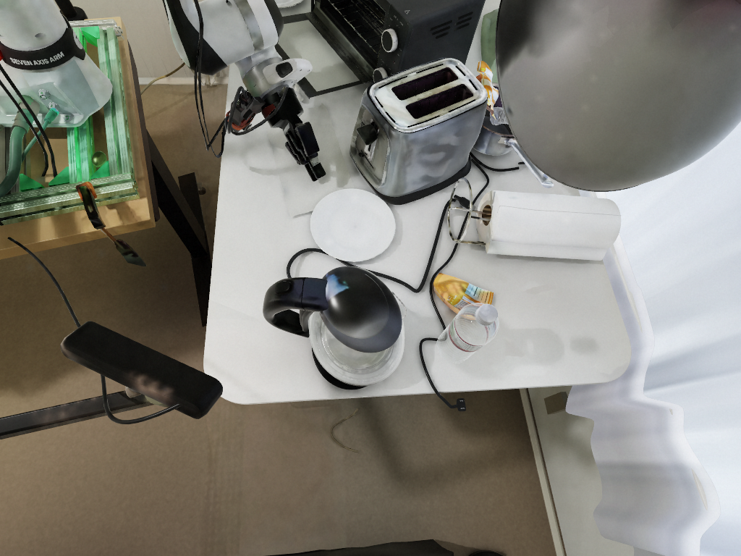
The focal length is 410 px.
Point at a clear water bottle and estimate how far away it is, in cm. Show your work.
Position in the image: (470, 331)
Edges: (452, 320), (480, 348)
Apparent size = sqrt((480 - 452)^2 + (348 - 320)^2) = 40 px
Actual size ≈ 6.0 cm
Depth = focal length * actual size / apparent size = 410 * 6.0 / 40 = 61.5 cm
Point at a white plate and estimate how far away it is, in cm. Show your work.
Position in the image: (355, 235)
Edges: (310, 225), (395, 225)
Apparent size = 395 - 310 = 85 px
Actual size ≈ 17.1 cm
Depth = focal length * actual size / apparent size = 410 * 17.1 / 85 = 82.5 cm
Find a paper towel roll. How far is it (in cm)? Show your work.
Position in the image: (519, 227)
Edges: (546, 256), (550, 194)
Apparent size = sqrt((550 - 546)^2 + (256 - 194)^2) = 62 px
Actual size ≈ 12.1 cm
Depth = focal length * actual size / apparent size = 410 * 12.1 / 62 = 80.0 cm
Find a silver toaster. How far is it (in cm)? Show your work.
Position in the image: (441, 119)
Edges: (352, 159), (487, 102)
Apparent size = sqrt((487 - 352)^2 + (159 - 102)^2) = 147 px
Actual size ≈ 28.8 cm
Depth = focal length * actual size / apparent size = 410 * 28.8 / 147 = 80.3 cm
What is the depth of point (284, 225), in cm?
83.0
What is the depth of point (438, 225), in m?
0.852
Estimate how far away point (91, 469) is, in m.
1.277
